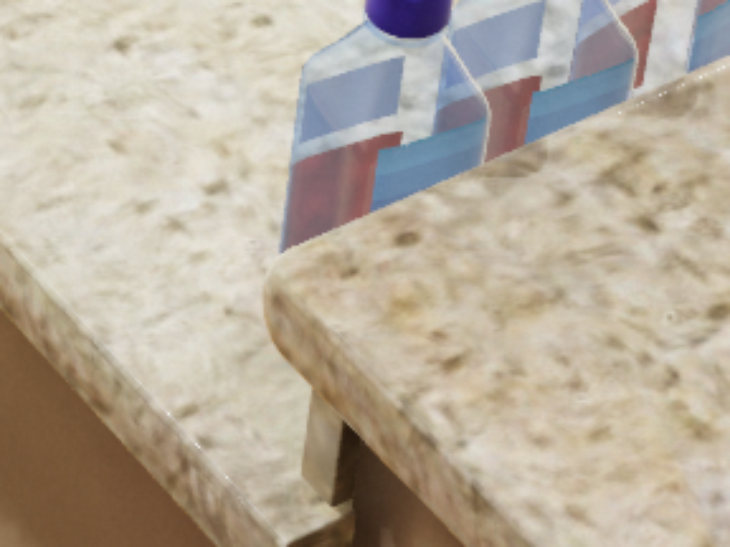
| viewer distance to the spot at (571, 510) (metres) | 2.03 |
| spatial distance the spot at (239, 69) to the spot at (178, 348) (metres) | 0.15 |
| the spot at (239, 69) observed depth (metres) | 2.34 |
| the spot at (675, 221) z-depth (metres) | 2.13 |
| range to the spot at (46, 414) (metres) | 2.36 |
